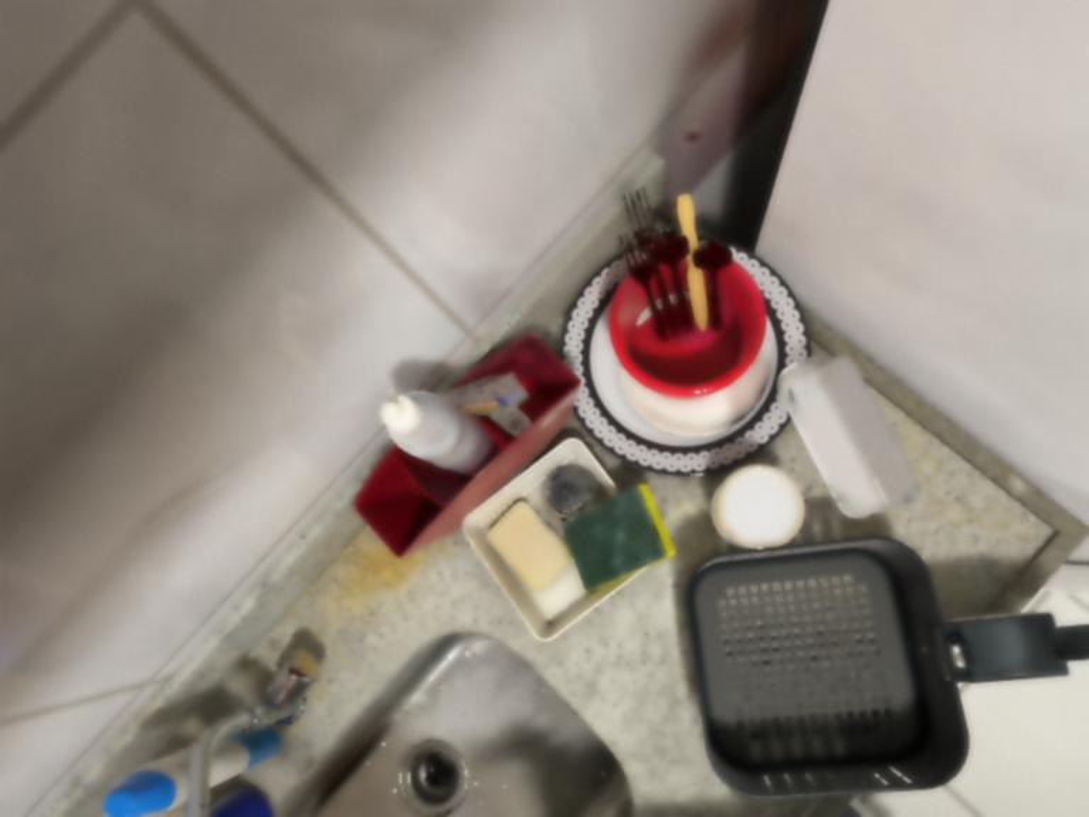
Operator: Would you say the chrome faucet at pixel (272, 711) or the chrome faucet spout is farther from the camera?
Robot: the chrome faucet
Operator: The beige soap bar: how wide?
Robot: 5.7 centimeters
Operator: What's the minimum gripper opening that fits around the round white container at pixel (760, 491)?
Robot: 8.2 centimeters
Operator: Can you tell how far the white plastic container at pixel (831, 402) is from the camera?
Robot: 67.8 centimeters
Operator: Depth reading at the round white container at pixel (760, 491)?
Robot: 68.0 centimeters
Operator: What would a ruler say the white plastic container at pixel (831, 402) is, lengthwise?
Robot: 16.6 centimeters
